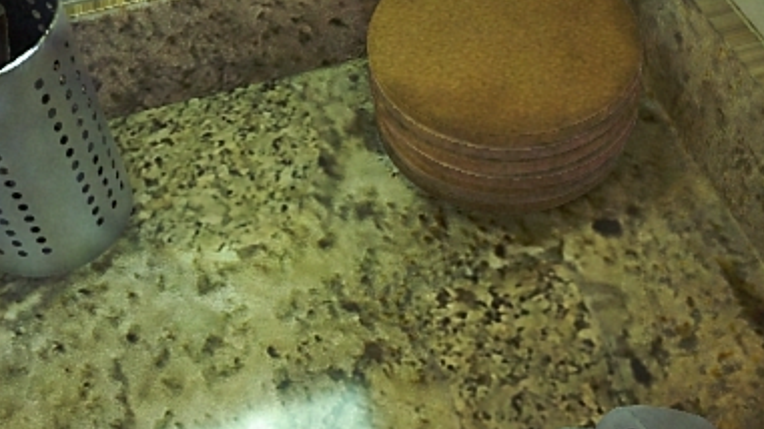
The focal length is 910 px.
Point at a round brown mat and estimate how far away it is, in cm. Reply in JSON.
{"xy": [558, 23], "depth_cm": 60.8}
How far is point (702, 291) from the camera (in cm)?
57.3
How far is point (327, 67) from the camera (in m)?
0.72
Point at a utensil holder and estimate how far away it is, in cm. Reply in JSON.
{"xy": [15, 95], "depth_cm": 49.6}
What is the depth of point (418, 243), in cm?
61.2
